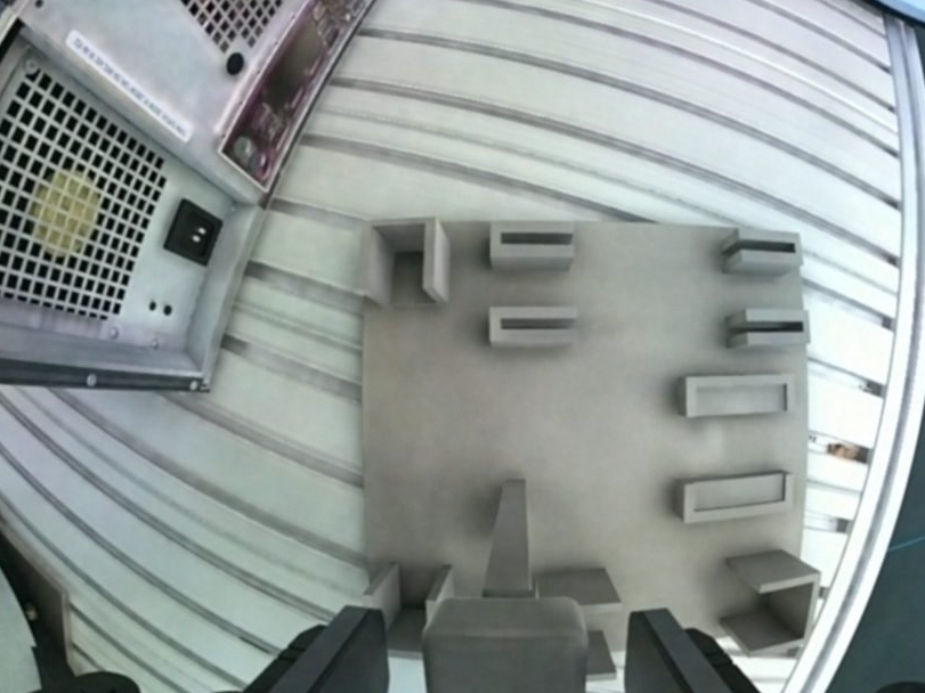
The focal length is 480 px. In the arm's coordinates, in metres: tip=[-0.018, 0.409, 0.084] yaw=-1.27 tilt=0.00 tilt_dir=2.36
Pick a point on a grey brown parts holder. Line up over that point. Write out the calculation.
Grey brown parts holder: at (630, 450)
Where the gripper would land: (506, 647)
Error right in the image ≈ 0.053 m
Error up in the image ≈ 0.025 m
Image right, in the arm's axes = (cos(yaw), sin(yaw)) = (cos(-1.27), sin(-1.27)) = (0.296, -0.955)
Image up, in the arm's axes = (-sin(yaw), cos(yaw)) = (0.955, 0.296)
Move = error right × image right + error up × image up = 0.053 × (0.296, -0.955) + 0.025 × (0.955, 0.296) = (0.040, -0.043) m
New position = tip + move = (-0.018, 0.409) + (0.040, -0.043) = (0.022, 0.366) m
Length of the move = √(0.040² + (-0.043)²) = 0.059 m
Lined up before the move (within 0.02 m)? 0.059 ≥ 0.02, so no
